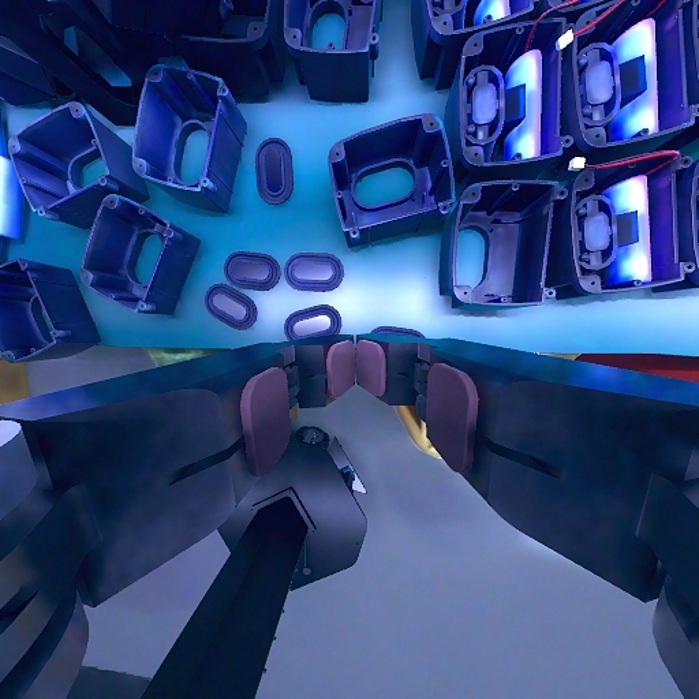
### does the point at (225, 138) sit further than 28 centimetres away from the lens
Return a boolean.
False

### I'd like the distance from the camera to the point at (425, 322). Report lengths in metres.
0.169 metres.

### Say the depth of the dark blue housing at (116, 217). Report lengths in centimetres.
16.5 centimetres.

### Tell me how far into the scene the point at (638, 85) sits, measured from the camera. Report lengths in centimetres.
12.1 centimetres.

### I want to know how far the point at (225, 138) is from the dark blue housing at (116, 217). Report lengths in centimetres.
10.9 centimetres.

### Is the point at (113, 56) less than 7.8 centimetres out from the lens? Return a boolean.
False

